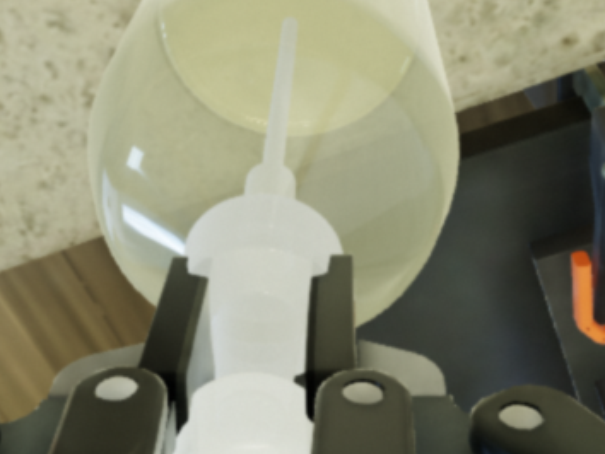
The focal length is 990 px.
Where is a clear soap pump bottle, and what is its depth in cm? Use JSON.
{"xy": [224, 84], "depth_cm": 16.9}
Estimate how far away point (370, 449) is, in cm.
11.0
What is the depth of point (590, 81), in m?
0.378
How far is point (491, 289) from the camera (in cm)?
42.0
